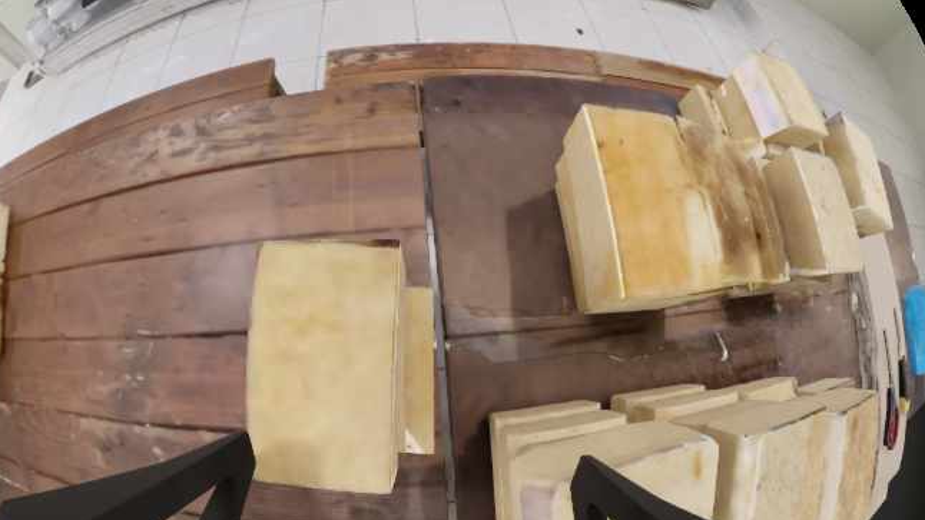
Centering the claw on the orange stained block seen at x=667, y=229 means moving it 15.4 centimetres to the right and 5.1 centimetres up.
Relative to the gripper, the speckled block seen at x=814, y=214 is on the right.
Lining up the fingers on the yellow block seen at x=330, y=317 means moving them 5.1 centimetres to the left and 0.4 centimetres up.
The planar move that aligns the end effector with the dark stained block seen at x=709, y=151 is 21.3 centimetres to the right and 11.1 centimetres up.
The planar move that aligns the end effector with pixel x=639, y=278 is 12.7 centimetres to the right and 2.3 centimetres up.
The horizontal offset in the image from the tool tip to the cream rectangular block seen at x=723, y=396 is 24.1 centimetres to the right.
